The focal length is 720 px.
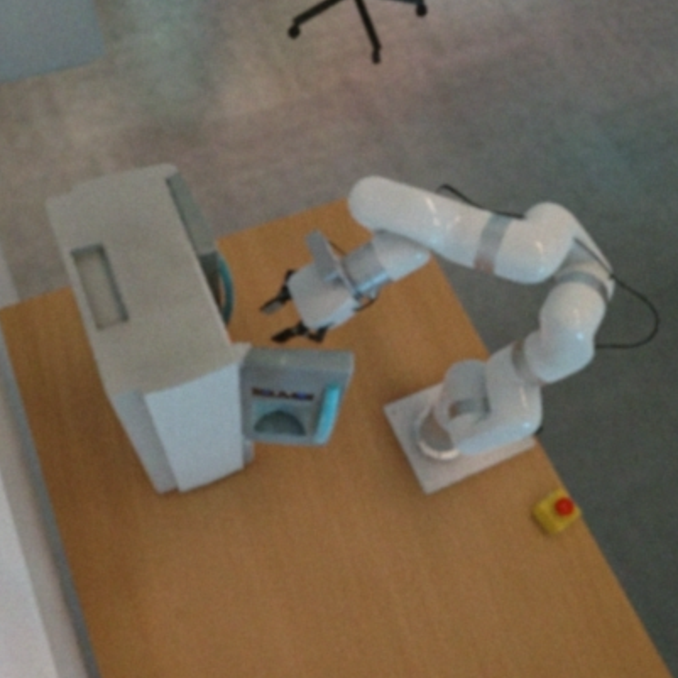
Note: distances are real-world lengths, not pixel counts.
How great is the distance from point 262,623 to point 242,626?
41mm

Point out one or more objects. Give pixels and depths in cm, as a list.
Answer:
- toy fridge (208, 404): 114.0 cm
- stop button (553, 521): 152.5 cm

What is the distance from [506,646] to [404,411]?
1.759 feet

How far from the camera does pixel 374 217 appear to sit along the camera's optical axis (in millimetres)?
1127

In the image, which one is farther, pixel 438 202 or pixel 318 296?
pixel 318 296

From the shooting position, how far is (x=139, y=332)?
105.2cm

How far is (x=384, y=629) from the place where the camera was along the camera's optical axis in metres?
1.452

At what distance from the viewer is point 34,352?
163.0 centimetres

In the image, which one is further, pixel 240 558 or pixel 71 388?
pixel 71 388

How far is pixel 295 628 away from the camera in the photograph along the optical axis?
1438 millimetres

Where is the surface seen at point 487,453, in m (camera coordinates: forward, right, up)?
(1.628, 0.337, -0.260)

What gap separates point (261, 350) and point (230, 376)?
6.5cm

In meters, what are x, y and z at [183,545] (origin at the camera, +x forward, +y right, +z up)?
(1.485, -0.322, -0.426)

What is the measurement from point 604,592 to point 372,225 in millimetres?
961

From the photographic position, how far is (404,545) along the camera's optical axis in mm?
1528

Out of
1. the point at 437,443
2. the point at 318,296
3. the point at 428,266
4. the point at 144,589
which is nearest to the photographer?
the point at 318,296

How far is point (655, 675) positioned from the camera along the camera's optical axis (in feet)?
4.807

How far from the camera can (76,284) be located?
1074 mm
